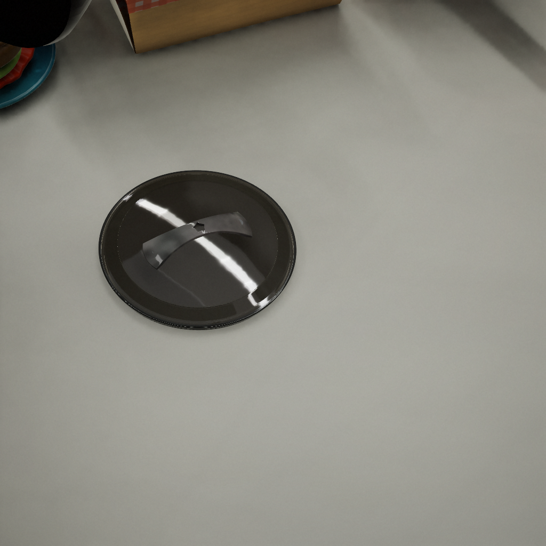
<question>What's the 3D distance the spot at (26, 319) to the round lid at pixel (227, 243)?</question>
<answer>11.9cm</answer>
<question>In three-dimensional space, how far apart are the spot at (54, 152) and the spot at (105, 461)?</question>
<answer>21.2cm</answer>
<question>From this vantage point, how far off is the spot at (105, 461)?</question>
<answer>87.6cm</answer>
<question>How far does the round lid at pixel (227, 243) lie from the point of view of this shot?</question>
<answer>94.9cm</answer>
